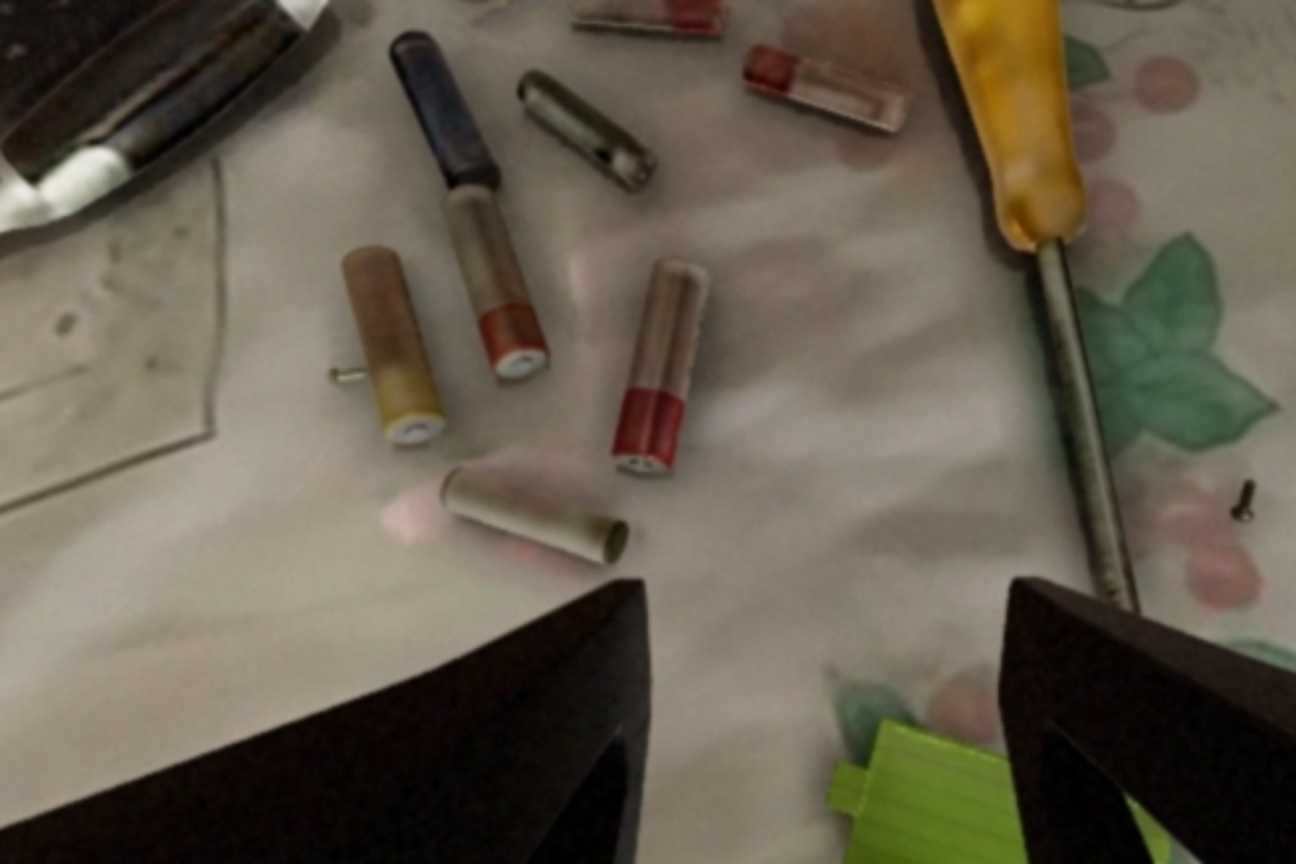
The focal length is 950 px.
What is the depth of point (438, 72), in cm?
24.7
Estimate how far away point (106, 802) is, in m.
0.04
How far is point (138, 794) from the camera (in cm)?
3.6
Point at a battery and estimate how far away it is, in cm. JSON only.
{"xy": [417, 393], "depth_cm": 21.8}
